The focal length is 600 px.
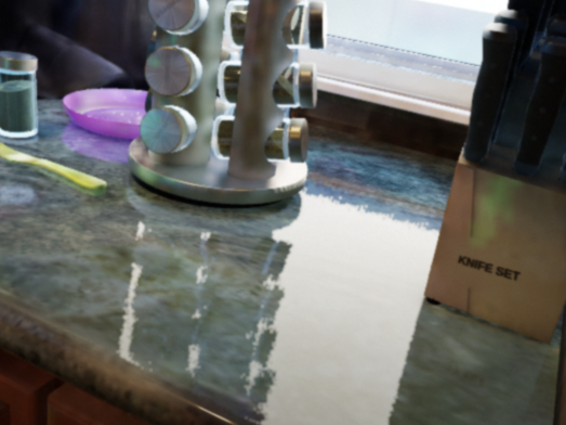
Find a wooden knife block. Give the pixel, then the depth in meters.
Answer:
[523,230], 0.420 meters

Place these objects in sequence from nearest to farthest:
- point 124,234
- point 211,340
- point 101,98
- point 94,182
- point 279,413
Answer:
1. point 279,413
2. point 211,340
3. point 124,234
4. point 94,182
5. point 101,98

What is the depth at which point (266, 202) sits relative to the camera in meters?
0.596

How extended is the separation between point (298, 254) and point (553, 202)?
0.695 ft

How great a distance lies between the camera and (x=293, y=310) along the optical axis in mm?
437

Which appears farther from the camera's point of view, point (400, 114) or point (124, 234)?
point (400, 114)

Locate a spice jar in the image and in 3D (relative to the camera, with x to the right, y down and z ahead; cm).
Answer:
(301,82), at (1.7, -12.1, 56.1)

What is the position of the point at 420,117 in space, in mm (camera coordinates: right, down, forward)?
(201, -139, 875)

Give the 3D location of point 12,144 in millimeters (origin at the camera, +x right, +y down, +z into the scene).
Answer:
(-301, -75, 671)

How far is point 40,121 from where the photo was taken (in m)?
0.763

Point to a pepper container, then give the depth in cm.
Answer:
[13, 118], 67.8 cm

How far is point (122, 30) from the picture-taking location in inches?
37.59

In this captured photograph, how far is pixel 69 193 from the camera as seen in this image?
57.2cm

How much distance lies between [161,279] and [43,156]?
0.930 feet

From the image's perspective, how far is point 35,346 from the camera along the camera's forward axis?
37.3 centimetres

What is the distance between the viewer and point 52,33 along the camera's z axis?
0.931 meters

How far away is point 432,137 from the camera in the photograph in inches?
34.48

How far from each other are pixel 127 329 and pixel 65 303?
5.1cm

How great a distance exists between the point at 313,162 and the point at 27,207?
365 mm

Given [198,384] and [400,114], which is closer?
[198,384]
